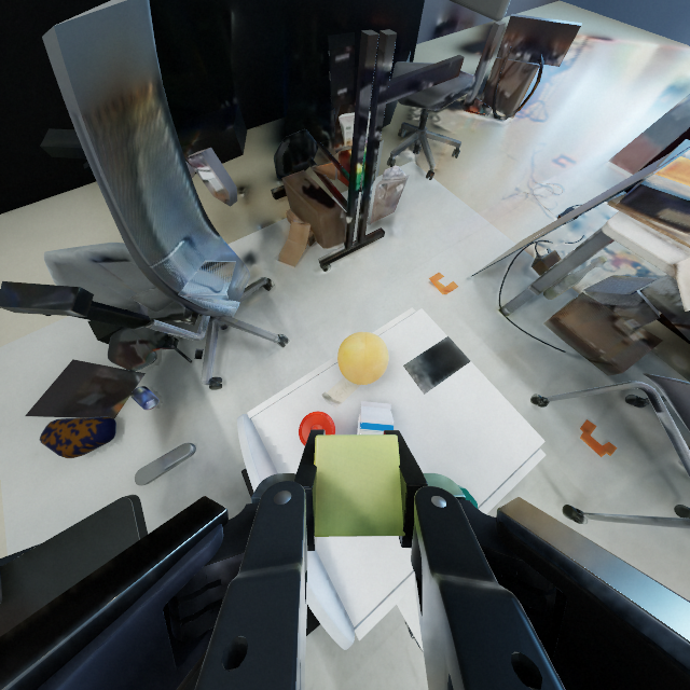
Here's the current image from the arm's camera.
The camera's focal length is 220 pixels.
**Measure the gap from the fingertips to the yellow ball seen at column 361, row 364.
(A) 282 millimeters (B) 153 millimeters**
B

